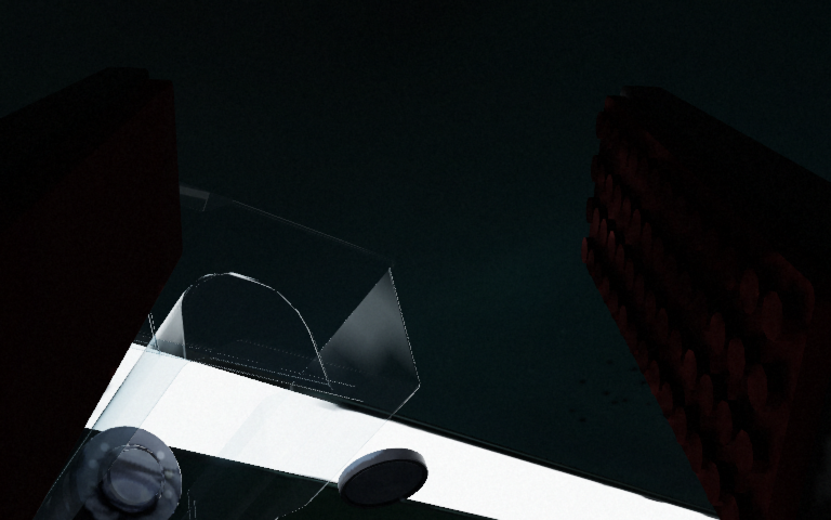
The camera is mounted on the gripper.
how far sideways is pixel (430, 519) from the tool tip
right by 1.7 cm
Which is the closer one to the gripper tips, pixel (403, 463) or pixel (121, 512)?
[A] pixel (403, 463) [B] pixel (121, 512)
B
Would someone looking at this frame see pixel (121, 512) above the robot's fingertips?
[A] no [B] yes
A
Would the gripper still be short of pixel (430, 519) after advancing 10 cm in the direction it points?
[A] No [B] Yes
B
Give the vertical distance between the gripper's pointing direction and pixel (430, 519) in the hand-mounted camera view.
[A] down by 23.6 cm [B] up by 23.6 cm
A
